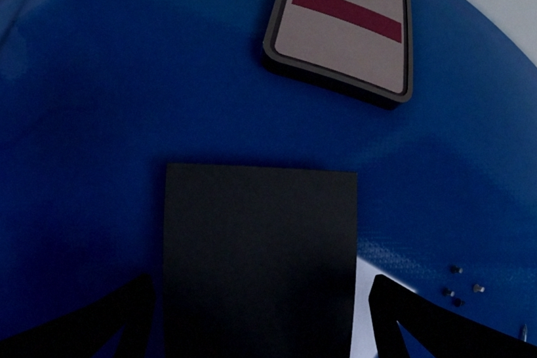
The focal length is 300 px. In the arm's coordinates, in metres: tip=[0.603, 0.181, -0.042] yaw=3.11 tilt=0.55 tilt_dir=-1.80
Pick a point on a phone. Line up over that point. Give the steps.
Phone: pixel (368, 23)
Spot straight below the gripper: (259, 286)
Gap right in the picture ≈ 0.052 m
Gap up in the picture ≈ 0.127 m
Picture right, in the arm's axes = (cos(yaw), sin(yaw)) = (cos(3.11), sin(3.11)) = (-1.000, 0.032)
Picture up, in the arm's axes = (-sin(yaw), cos(yaw)) = (-0.032, -1.000)
Move = gap right · picture right + gap up · picture up = 0.052 · (-1.000, 0.032) + 0.127 · (-0.032, -1.000) = (-0.056, -0.125) m
New position = tip + move = (0.603, 0.181) + (-0.056, -0.125) = (0.547, 0.056) m
Distance to move = √((-0.056)² + (-0.125)²) = 0.137 m
Lined up before the move (within 0.02 m)? 0.137 ≥ 0.02, so no
